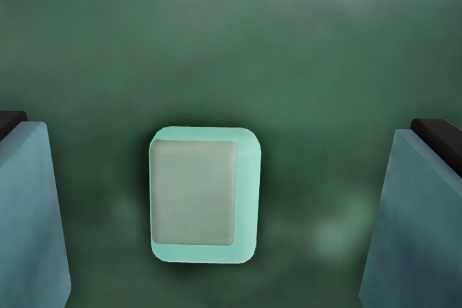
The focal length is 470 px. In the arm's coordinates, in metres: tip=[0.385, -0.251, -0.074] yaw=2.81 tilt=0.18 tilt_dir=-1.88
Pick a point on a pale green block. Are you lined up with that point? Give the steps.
Pale green block: at (186, 183)
Going straight down, the gripper lands at: (214, 187)
Offset right in the picture ≈ -0.004 m
Offset up in the picture ≈ 0.001 m
Picture right, in the arm's axes = (cos(yaw), sin(yaw)) = (cos(2.81), sin(2.81)) = (-0.946, 0.326)
Picture up, in the arm's axes = (-sin(yaw), cos(yaw)) = (-0.326, -0.946)
Move = offset right × picture right + offset up × picture up = -0.004 × (-0.946, 0.326) + 0.001 × (-0.326, -0.946) = (0.003, -0.002) m
Target = tip + move = (0.385, -0.251) + (0.003, -0.002) = (0.388, -0.253) m
Length of the move = √(0.003² + (-0.002)²) = 0.004 m
Lined up (within 0.02 m)? 0.004 < 0.02, so yes
